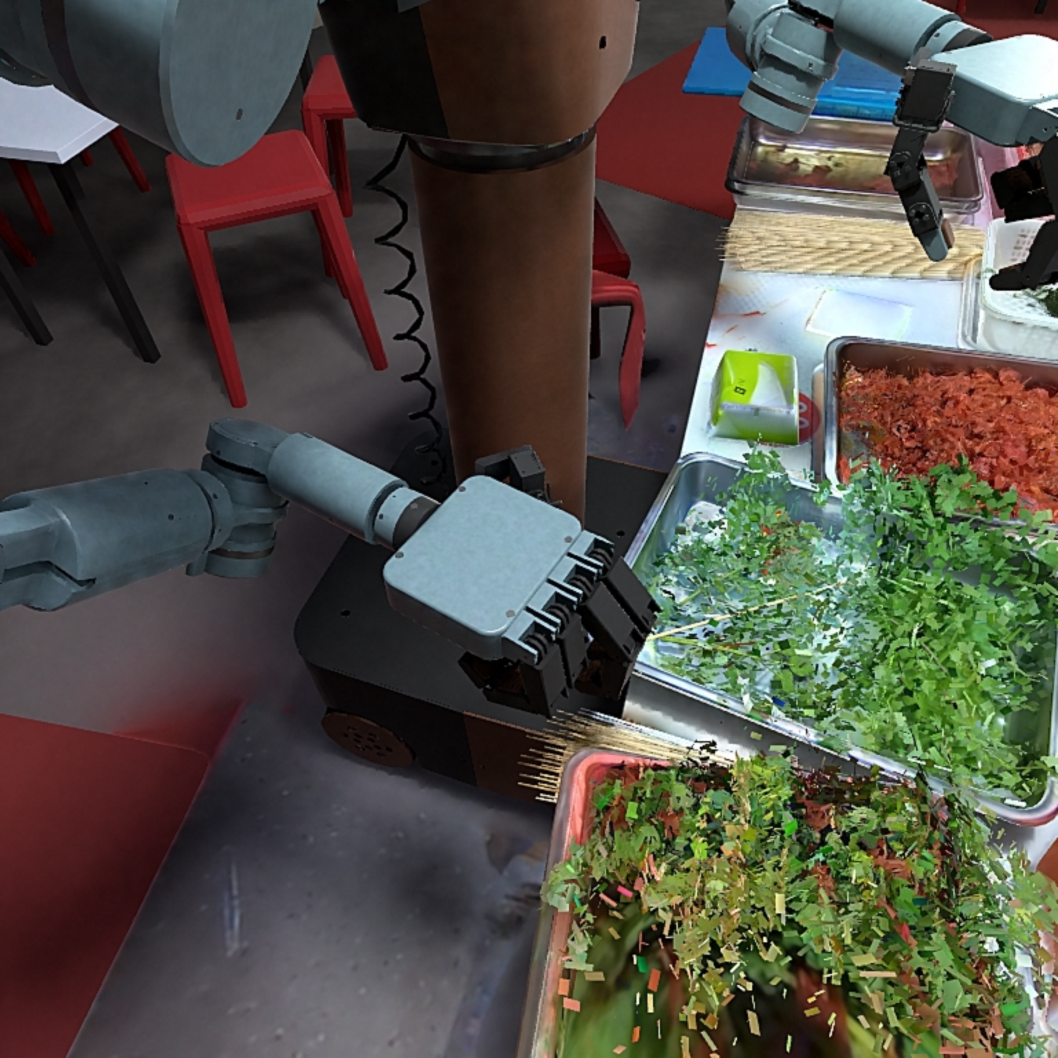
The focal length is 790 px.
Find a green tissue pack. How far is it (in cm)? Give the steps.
Position in the image: (774, 400)
Opposite edges: (710, 391), (798, 401)
Span in the image = sqrt((798 - 710)^2 + (401 - 391)^2) = 89 px
Real span: about 9.7 cm
Depth = focal length * real span / span in the image = 790 * 9.7 / 89 = 86.1 cm
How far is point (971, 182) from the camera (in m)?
1.14
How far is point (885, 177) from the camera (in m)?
1.23
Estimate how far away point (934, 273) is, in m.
1.05
